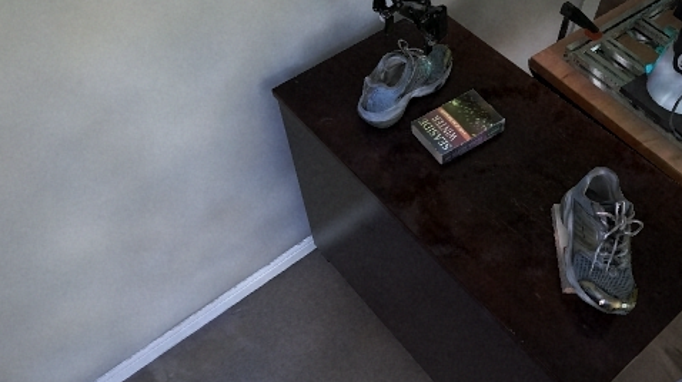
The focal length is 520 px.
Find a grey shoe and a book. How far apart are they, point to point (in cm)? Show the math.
Grey shoe: pixel (387, 89), depth ≈ 105.0 cm
Book: pixel (468, 128), depth ≈ 108.4 cm
Difference across the image ≈ 18.3 cm
Depth difference = 108.4 - 105.0 = 3.4 cm
Straight-line distance = √(difference across the image² + depth difference²) = √(18.3² + 3.4²) = 18.6 cm
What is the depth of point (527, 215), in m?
1.011
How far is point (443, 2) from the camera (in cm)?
145.7
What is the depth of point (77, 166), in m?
1.052
